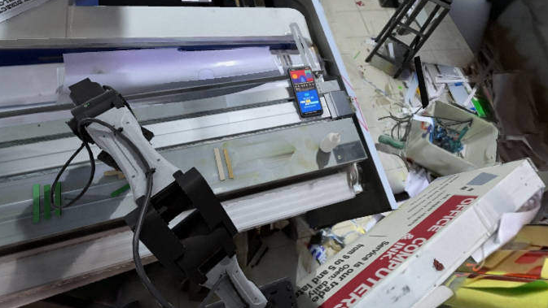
Need to know the nearer one: the black smartphone or the green bar at 37,211.
Answer: The green bar
I'd like the real length of the black smartphone, please. (Unit: centimetres)
Answer: 17 cm
